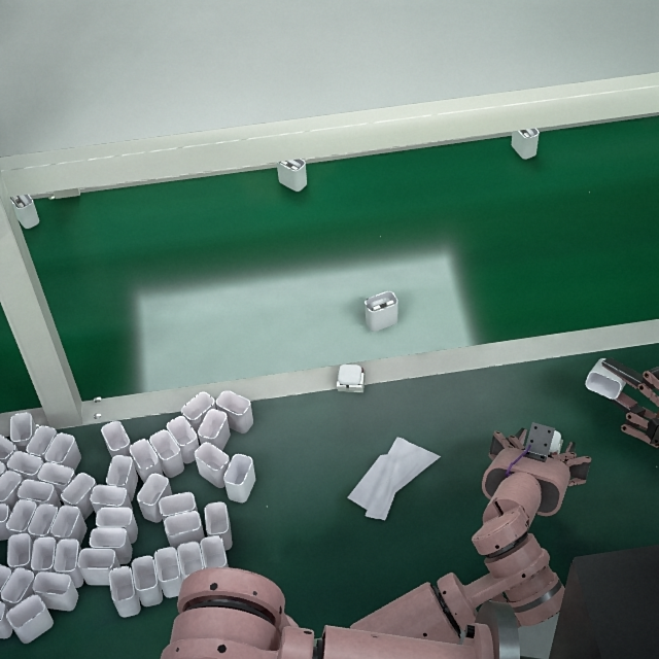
1. For this image, determine the depth of the empty shell at 218,525. In metres, please.
About 1.53 meters
2. What's the depth of the grey post at 40,324 in this frame, in metres?
About 1.47 meters
3. Check which of point 569,239 and the white cloth at 370,491 is farther from the camera.
Point 569,239
